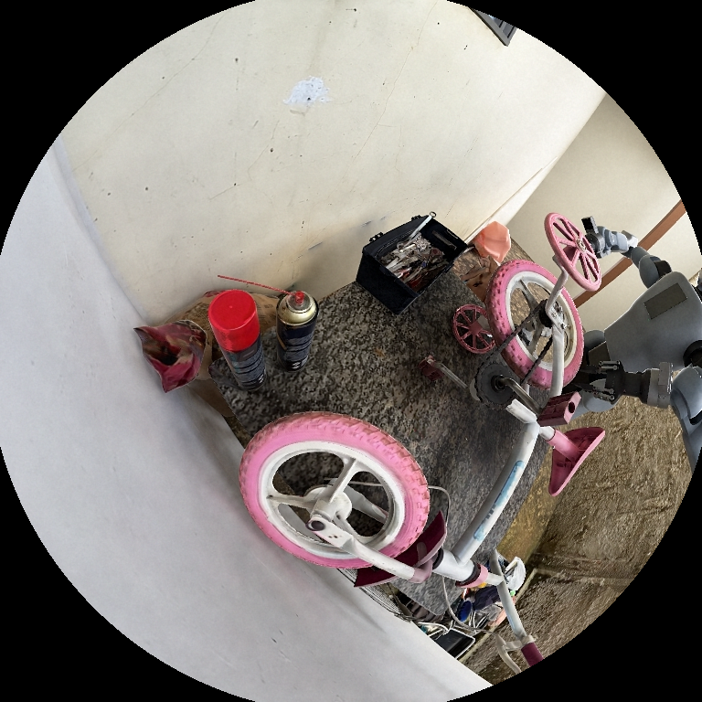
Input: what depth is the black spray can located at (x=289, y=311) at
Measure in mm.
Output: About 284 mm.
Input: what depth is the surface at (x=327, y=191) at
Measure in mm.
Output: About 550 mm.
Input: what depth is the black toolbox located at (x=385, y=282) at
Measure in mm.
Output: About 492 mm.
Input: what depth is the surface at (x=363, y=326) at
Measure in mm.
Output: About 510 mm.
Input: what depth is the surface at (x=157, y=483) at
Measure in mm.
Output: About 156 mm.
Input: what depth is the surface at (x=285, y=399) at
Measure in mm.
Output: About 407 mm.
